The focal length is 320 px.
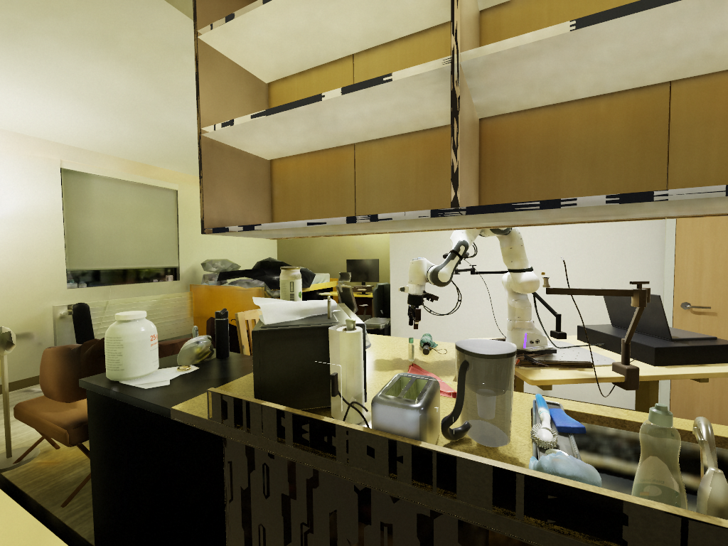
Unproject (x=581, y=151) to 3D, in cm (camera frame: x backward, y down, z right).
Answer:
(-79.3, -30.3, 54.4)

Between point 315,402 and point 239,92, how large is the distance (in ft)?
3.58

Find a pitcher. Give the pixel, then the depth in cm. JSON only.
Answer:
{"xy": [489, 384], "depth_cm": 84.0}

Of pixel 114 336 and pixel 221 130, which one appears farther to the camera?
pixel 114 336

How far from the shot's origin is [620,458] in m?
1.00

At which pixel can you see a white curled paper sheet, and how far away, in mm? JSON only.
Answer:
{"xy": [284, 307], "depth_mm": 1119}

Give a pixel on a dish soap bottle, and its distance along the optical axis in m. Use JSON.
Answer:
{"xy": [662, 481], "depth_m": 0.556}

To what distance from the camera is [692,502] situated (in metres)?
0.86

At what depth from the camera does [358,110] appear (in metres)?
0.83

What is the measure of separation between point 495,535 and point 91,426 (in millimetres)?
1791

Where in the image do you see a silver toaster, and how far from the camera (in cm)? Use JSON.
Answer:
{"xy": [389, 402], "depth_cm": 77.1}

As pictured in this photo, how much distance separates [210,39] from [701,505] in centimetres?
159.0

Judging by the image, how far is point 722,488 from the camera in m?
0.53

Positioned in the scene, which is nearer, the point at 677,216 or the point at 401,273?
the point at 677,216

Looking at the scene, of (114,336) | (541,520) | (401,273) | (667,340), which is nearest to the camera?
(541,520)

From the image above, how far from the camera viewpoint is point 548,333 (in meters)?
2.86

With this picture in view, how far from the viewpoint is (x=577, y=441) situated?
105.3 centimetres

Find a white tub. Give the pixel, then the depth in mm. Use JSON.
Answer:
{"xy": [132, 335], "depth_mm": 1412}

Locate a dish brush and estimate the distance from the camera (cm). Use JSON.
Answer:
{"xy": [549, 440], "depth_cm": 84.7}

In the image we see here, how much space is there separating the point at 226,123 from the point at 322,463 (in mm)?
980

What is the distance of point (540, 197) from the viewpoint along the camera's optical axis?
838 millimetres

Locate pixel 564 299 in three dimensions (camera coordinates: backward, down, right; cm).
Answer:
(-279.5, 23.5, 176.1)

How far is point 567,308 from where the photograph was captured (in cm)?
278.6
